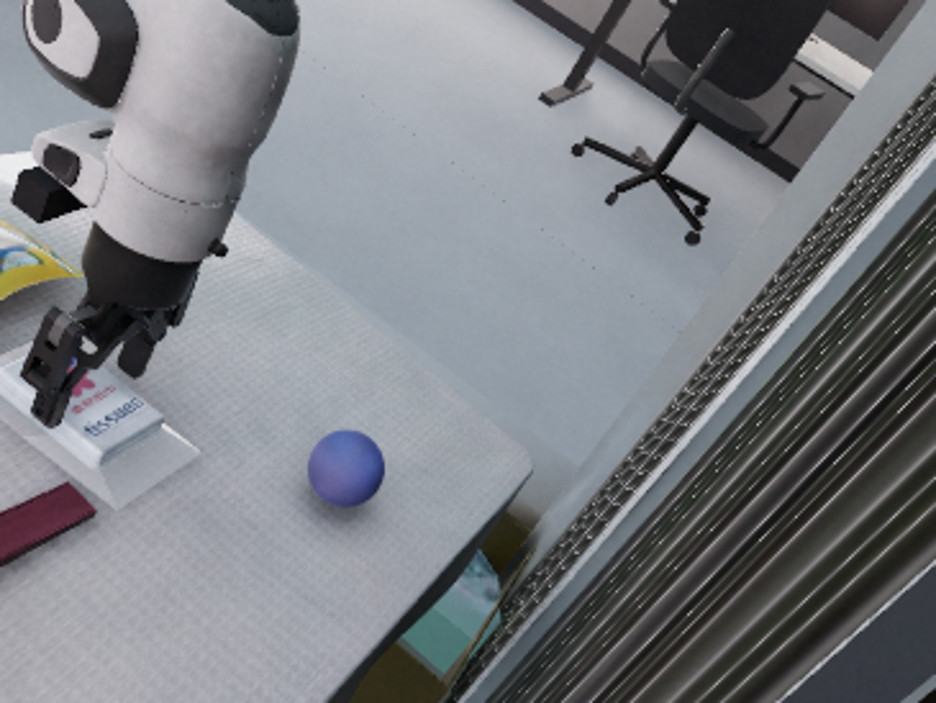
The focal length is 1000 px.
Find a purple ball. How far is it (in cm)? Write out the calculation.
Location: (342, 478)
Edges: (318, 496), (373, 441)
Apparent size = sqrt((373 - 318)^2 + (496 - 441)^2) = 78 px
True size ≈ 6.0 cm
Depth = focal length * true size / apparent size = 1000 * 6.0 / 78 = 76.9 cm
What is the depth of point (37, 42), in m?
0.609
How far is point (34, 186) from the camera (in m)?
0.638
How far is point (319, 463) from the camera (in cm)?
77.9
